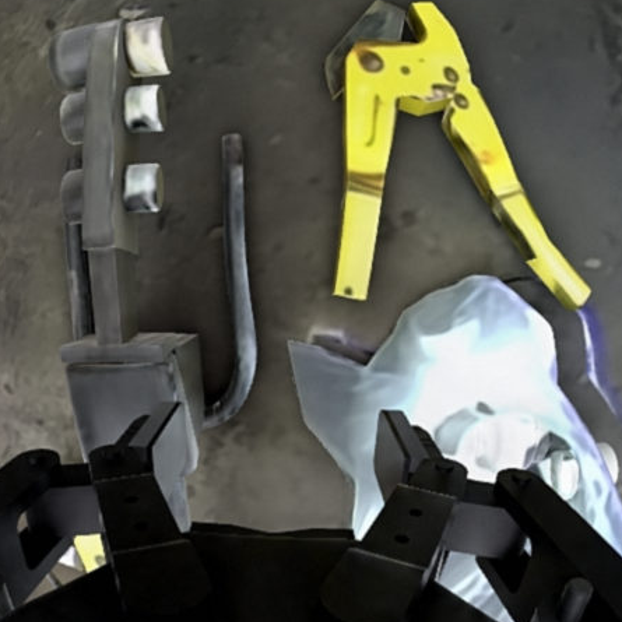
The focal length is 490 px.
Should you shift left or right to be lined up with the grey pipe welding heater near x=104, y=182?
Answer:
That's left.
You're looking through the wrist camera. How would you move to aim straight at the yellow pipe cutter near x=438, y=76? [meters]
Answer:
0.094 m to the right and 0.168 m up should do it.
Determine how far the end effector tips are from the surface at x=119, y=401. [meters]
Answer:
I'd put it at 0.071 m.
Say how the jaws should travel, in their own frame, to arrive at the surface at x=113, y=101. [meters]
Answer:
You'd move 0.072 m to the left, 0.122 m up and 0.055 m forward.
